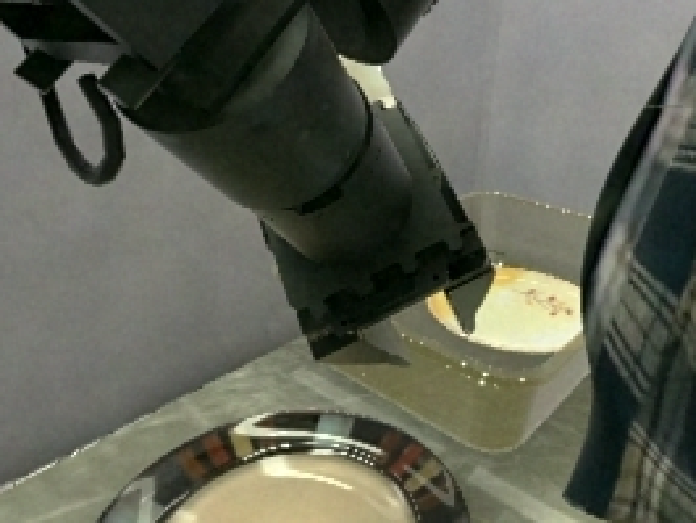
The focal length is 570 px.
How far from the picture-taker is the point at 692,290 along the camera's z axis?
220 mm

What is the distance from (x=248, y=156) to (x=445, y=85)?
0.647 m

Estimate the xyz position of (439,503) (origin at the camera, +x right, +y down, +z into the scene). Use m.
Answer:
(0.068, 0.156, 0.396)

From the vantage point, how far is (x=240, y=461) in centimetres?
44.9

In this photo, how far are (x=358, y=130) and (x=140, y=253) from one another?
0.390 meters

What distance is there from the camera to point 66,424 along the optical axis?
1.770 ft

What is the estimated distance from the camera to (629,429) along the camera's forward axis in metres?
0.238

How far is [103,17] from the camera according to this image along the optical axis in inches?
4.34

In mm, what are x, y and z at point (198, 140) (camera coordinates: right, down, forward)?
(-35, -32, 148)

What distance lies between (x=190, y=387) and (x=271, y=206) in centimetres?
46.8

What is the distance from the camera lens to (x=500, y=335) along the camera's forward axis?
60.8 centimetres

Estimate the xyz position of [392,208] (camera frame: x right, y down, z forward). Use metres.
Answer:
(0.020, -0.022, 0.216)

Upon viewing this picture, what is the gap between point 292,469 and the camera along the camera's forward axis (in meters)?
0.448

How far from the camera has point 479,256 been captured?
224 millimetres

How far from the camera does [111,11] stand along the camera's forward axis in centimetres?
11.1
